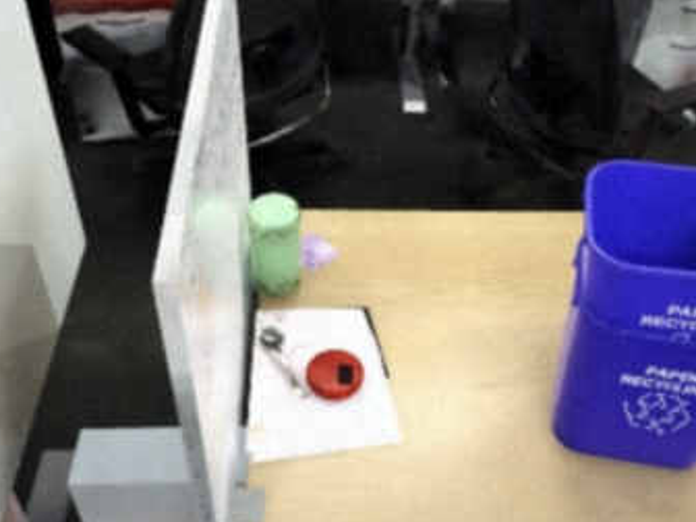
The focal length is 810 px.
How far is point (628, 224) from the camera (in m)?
1.134
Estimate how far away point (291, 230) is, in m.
1.334
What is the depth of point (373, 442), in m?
1.216
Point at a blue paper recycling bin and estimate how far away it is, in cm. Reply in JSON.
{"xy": [649, 417], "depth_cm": 113.7}
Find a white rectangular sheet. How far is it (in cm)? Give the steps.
Position in the image: (309, 330)
Opposite edges: (250, 387), (387, 368)
Size in pixels = √((387 - 250)² + (387 - 368)²) = 138 px
Physical size ≈ 21.9 cm
Distance from the camera = focal length · physical size / size in pixels = 810 · 21.9 / 138 = 128.5 cm
